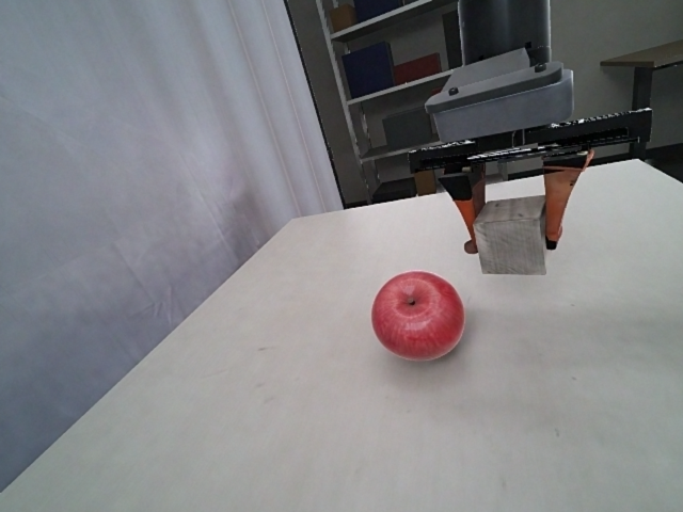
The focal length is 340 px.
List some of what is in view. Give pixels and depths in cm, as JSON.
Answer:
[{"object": "plain wooden cube", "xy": [511, 241], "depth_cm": 26.8}, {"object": "red toy apple", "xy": [418, 306], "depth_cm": 27.9}]

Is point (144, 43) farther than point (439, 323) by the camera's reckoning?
Yes

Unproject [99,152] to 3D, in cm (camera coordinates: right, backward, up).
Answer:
(-35.2, -49.8, 15.1)

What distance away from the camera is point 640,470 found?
0.633 ft

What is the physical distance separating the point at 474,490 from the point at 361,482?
0.072m

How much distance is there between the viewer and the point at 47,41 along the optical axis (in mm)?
450

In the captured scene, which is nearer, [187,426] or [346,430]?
[346,430]

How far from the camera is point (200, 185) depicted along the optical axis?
0.674m

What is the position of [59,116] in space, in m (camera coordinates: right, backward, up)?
(-0.374, -0.453, 0.184)

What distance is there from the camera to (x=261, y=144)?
2.897 ft

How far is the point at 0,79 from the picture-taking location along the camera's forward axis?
0.400 metres

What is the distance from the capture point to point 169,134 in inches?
24.29

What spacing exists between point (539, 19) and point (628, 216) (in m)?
0.336

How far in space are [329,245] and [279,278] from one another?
11.8cm

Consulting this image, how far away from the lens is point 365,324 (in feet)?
1.258

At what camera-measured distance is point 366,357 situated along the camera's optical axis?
336mm

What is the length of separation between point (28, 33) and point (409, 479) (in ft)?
2.119

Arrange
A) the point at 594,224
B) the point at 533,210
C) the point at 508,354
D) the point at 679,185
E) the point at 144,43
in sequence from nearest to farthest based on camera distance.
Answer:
the point at 533,210
the point at 508,354
the point at 594,224
the point at 679,185
the point at 144,43
